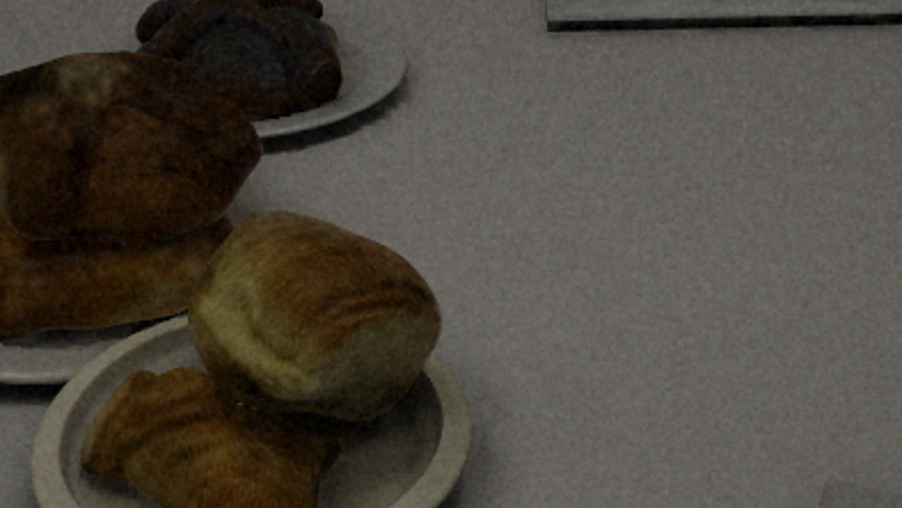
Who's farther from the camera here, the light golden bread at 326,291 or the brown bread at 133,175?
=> The brown bread is deeper.
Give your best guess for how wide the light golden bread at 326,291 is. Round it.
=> I'd say 3 inches.
